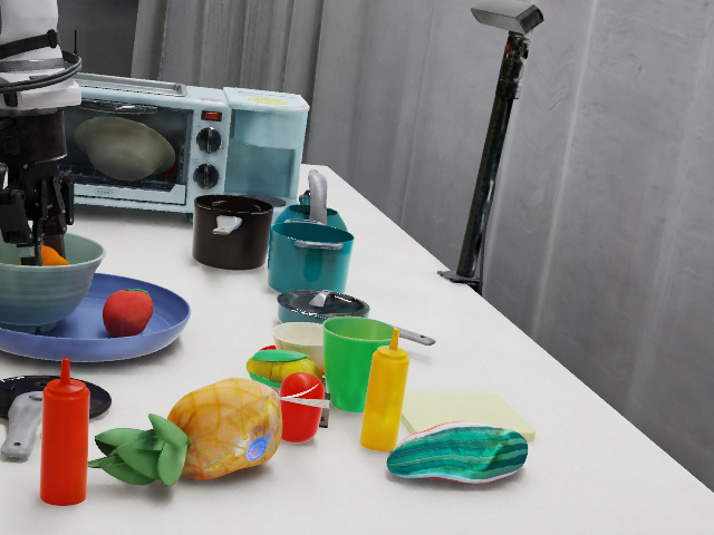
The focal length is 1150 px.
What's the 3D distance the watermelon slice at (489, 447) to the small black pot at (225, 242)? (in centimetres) around 68 cm
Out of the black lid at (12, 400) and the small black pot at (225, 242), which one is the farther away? the small black pot
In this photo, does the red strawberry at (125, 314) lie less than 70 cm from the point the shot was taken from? no
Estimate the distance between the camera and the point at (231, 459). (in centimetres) around 94 cm
